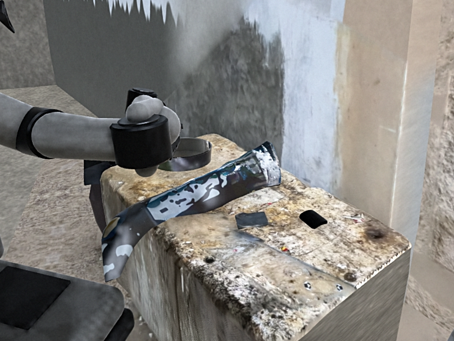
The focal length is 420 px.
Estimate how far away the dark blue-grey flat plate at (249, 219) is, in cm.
100.8
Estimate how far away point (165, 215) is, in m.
0.921
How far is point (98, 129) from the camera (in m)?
0.634
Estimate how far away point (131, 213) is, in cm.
88.6
